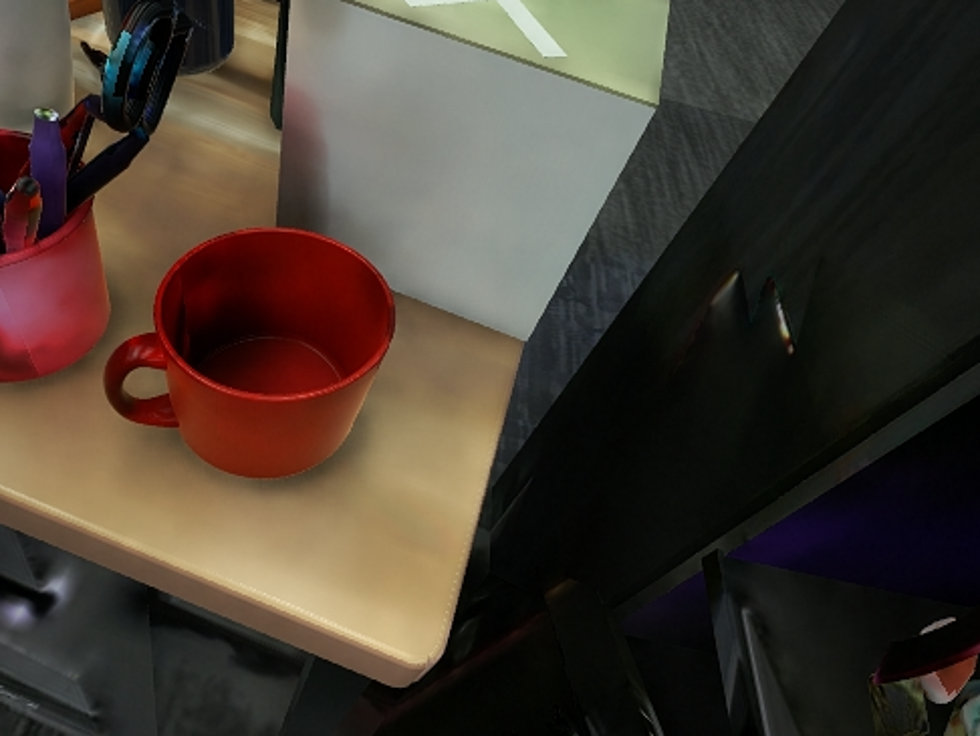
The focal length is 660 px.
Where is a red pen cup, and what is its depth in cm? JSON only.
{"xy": [63, 299], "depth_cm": 28.2}
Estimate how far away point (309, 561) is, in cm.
28.0
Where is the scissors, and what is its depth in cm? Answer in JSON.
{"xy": [138, 101], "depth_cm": 24.0}
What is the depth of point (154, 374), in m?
0.32
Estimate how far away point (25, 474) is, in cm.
28.0
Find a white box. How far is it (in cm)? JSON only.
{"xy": [486, 166], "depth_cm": 30.8}
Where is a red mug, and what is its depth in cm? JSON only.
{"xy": [236, 370], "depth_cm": 32.5}
